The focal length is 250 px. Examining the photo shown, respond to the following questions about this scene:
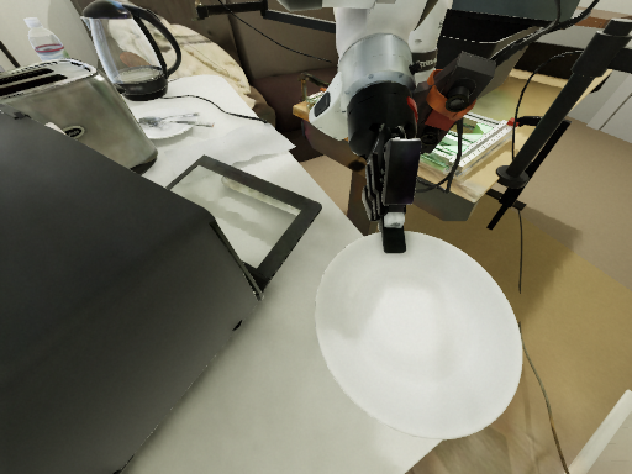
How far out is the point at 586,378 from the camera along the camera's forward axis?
98.6 cm

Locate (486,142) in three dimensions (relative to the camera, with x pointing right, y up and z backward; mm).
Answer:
(388, 214, -576)

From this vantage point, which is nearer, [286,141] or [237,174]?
[237,174]

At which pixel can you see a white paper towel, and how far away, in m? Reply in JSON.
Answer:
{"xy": [236, 145], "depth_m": 0.631}

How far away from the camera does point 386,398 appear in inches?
7.46

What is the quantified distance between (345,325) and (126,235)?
18.1 cm

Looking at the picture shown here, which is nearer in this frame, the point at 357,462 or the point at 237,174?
the point at 357,462

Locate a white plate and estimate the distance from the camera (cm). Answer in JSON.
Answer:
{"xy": [456, 377], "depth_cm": 20.2}

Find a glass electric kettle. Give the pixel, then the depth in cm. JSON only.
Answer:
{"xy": [131, 57], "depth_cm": 69.6}

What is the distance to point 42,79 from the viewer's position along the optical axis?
0.42 m

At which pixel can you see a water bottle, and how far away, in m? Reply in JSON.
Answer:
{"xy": [45, 49], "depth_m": 0.651}

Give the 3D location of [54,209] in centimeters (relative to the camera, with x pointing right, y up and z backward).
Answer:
(-19.6, 2.1, -19.1)

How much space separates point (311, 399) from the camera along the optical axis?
0.29 m

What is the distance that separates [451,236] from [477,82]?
4.431ft

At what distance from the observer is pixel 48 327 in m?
0.14

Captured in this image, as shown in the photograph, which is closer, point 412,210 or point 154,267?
point 154,267

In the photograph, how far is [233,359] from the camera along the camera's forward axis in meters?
0.32

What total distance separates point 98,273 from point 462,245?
5.138 ft

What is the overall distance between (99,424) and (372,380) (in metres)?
0.20

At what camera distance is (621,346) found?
1068mm

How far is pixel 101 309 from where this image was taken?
0.491 feet
